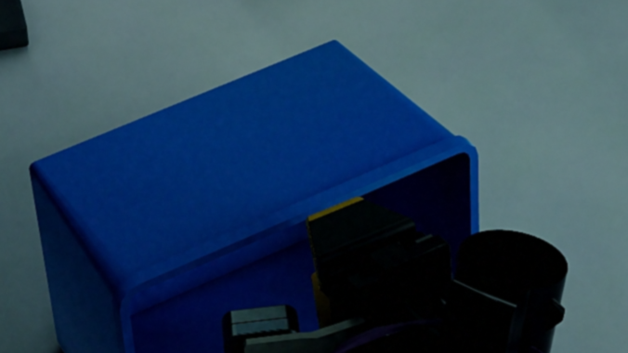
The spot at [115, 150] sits 1.55 metres from the camera.
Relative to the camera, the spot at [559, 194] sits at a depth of 1.74 metres.
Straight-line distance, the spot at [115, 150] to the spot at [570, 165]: 0.37 metres.
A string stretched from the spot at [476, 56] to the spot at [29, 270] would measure 0.37 metres.
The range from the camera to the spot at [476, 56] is 1.84 metres.
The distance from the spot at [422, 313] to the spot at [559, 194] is 0.39 metres.
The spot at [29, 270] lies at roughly 1.70 metres from the camera.
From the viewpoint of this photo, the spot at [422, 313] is 1.37 metres away.
